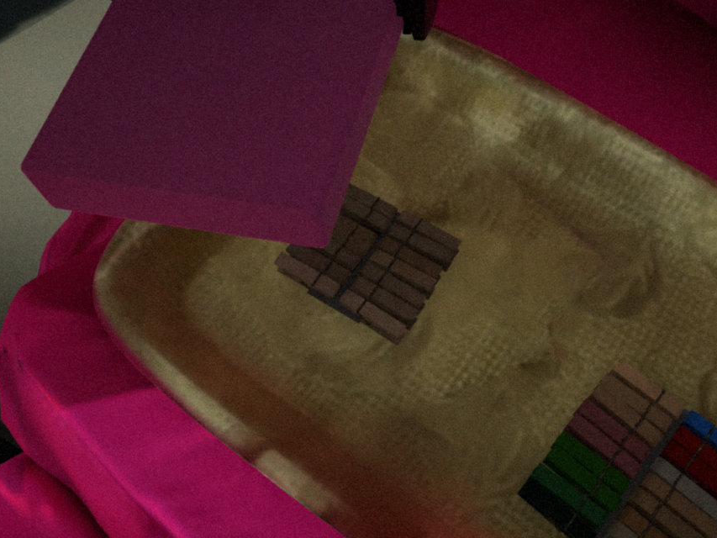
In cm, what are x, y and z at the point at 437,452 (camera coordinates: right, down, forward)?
(3.3, 7.6, 29.5)

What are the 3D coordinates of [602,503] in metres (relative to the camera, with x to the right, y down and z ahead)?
(0.095, 0.091, 0.276)

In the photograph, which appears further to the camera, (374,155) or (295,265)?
(374,155)

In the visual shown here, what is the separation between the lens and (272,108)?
168mm

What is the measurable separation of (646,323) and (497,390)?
3.06 inches

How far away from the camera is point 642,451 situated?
284mm

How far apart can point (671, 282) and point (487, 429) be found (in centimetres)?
11.5

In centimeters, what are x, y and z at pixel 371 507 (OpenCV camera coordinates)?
(0.5, 8.8, 26.6)

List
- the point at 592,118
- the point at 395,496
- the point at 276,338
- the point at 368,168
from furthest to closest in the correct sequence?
the point at 368,168
the point at 592,118
the point at 276,338
the point at 395,496

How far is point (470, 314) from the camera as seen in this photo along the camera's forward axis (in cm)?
32.4

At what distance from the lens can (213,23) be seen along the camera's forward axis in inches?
7.35

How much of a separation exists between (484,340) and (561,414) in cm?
4.5

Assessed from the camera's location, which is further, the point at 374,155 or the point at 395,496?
the point at 374,155

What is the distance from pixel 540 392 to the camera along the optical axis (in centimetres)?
30.6

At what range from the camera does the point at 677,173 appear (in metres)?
0.33

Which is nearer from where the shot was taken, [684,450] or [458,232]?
[684,450]

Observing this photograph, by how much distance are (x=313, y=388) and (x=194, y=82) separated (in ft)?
0.54

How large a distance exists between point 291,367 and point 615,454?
139mm

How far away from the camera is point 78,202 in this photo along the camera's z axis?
191 millimetres

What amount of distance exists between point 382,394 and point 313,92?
0.17 metres

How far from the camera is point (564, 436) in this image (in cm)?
28.7

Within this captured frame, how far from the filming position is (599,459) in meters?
0.28

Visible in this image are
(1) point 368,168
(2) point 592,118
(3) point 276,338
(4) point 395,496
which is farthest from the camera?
(1) point 368,168
